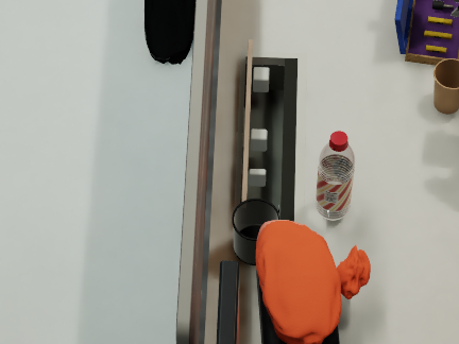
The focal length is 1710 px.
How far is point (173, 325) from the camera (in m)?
3.00
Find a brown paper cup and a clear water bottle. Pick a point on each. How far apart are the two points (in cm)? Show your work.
Brown paper cup: at (448, 86), depth: about 325.9 cm
Clear water bottle: at (327, 201), depth: about 305.9 cm
Offset across the image: about 32.5 cm
Depth offset = 325.9 - 305.9 = 20.0 cm
Distance = sqrt(offset across the image^2 + depth offset^2) = sqrt(32.5^2 + 20.0^2) = 38.2 cm
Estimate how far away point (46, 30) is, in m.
3.32
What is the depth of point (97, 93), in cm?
324.5
